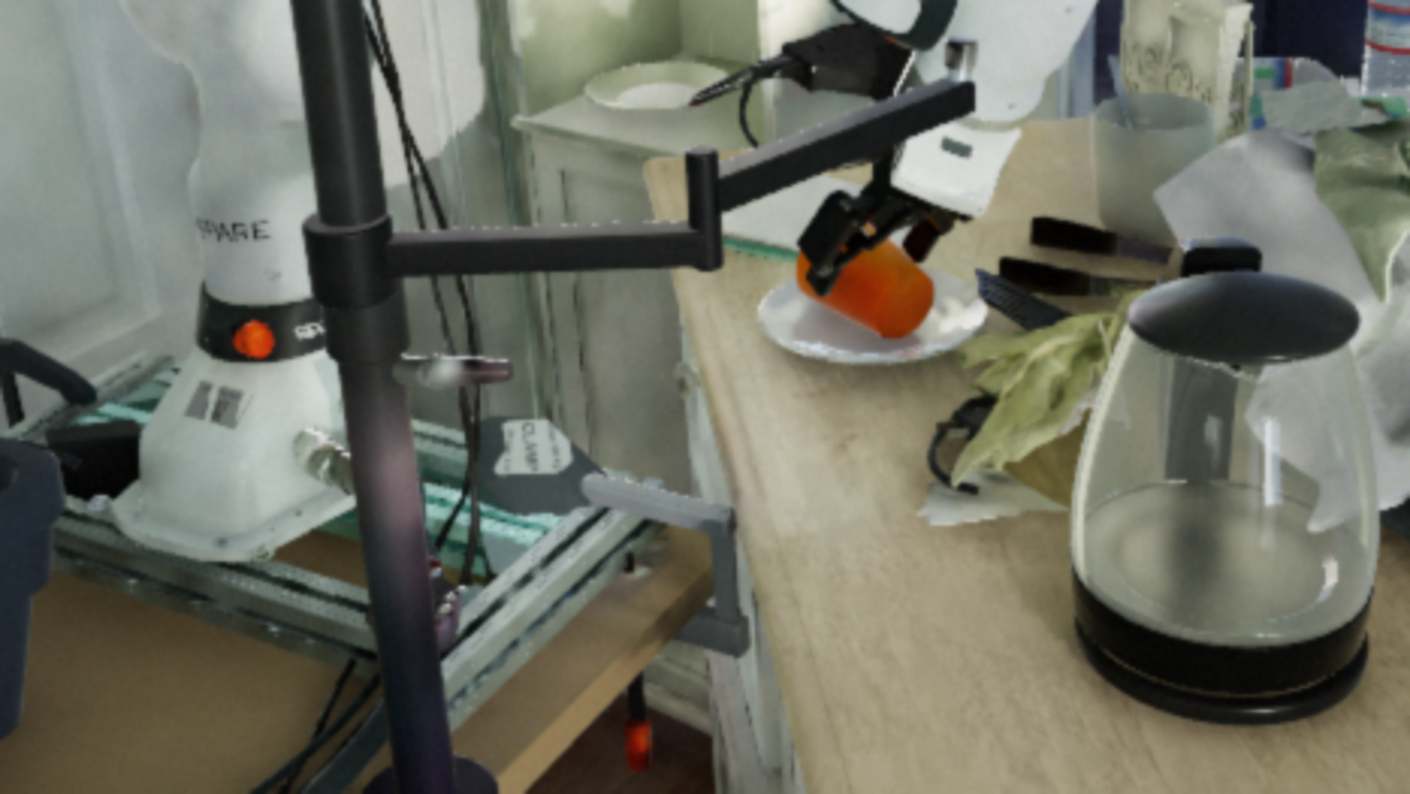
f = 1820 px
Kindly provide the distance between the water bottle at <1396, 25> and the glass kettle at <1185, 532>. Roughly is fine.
0.8 metres
